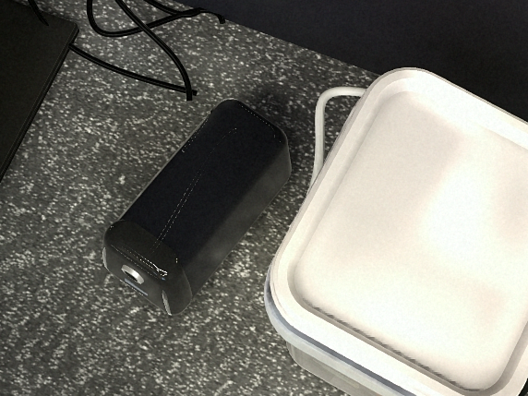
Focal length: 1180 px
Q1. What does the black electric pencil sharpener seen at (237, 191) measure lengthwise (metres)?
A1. 0.176 metres

